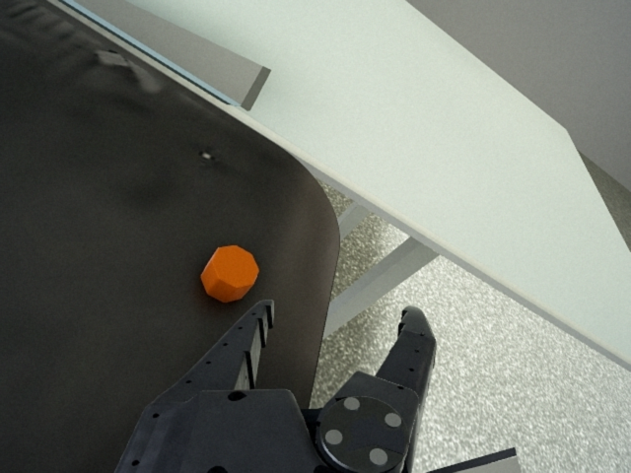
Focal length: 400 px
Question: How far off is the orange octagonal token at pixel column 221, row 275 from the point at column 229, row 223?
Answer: 2.5 inches

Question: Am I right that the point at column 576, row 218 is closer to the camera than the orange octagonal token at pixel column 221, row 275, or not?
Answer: nope

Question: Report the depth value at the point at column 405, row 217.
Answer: 16.7 inches

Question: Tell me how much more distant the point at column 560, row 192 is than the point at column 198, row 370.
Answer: 25.0 inches

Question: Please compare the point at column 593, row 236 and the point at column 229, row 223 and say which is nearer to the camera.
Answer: the point at column 229, row 223

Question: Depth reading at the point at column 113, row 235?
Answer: 9.4 inches

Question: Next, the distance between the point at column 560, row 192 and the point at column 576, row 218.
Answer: 2.5 inches

